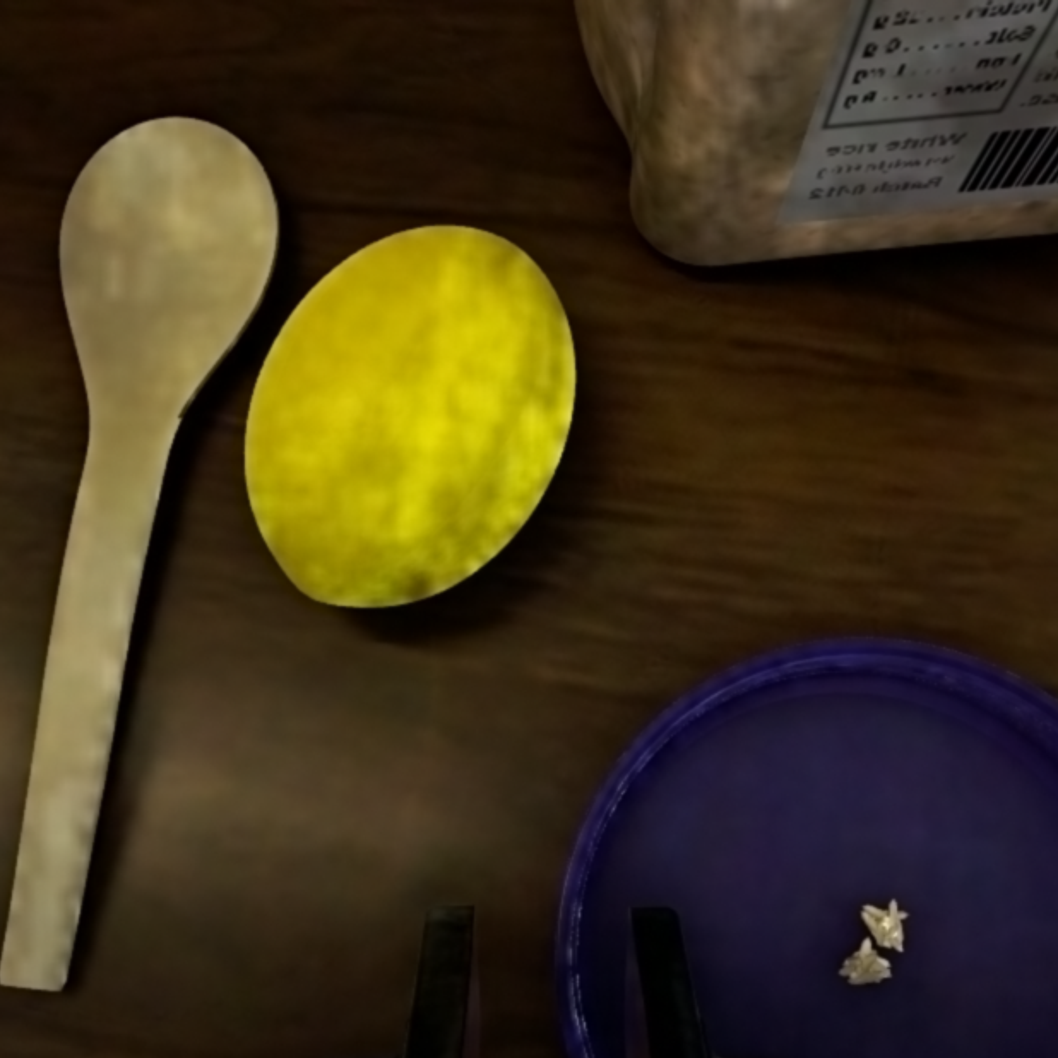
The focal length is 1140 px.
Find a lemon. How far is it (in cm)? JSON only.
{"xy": [456, 344], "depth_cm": 15.3}
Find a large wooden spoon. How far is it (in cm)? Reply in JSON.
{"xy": [206, 264], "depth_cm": 20.2}
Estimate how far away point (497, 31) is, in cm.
21.6
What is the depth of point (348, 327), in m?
0.154
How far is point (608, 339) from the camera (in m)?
0.202
